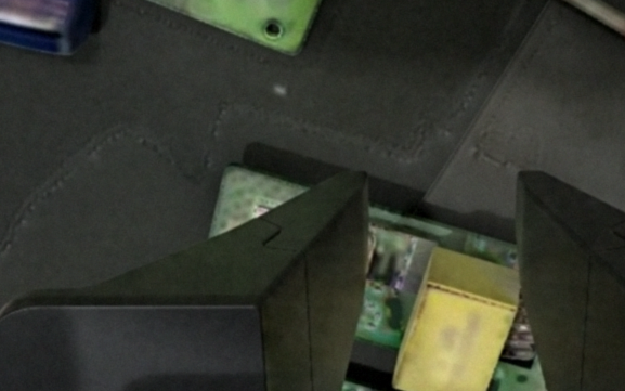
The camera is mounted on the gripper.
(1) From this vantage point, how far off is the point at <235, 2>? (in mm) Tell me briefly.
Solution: In camera coordinates, the point at <235, 2> has a depth of 250 millimeters.
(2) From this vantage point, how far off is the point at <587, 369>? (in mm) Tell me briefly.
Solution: In camera coordinates, the point at <587, 369> has a depth of 152 millimeters.
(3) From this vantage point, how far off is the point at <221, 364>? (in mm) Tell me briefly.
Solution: In camera coordinates, the point at <221, 364> has a depth of 133 millimeters.
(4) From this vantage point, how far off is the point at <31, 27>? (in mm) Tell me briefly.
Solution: In camera coordinates, the point at <31, 27> has a depth of 248 millimeters.
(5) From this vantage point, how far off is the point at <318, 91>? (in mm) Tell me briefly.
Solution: In camera coordinates, the point at <318, 91> has a depth of 260 millimeters.
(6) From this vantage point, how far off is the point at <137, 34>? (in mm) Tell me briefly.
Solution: In camera coordinates, the point at <137, 34> has a depth of 261 millimeters.
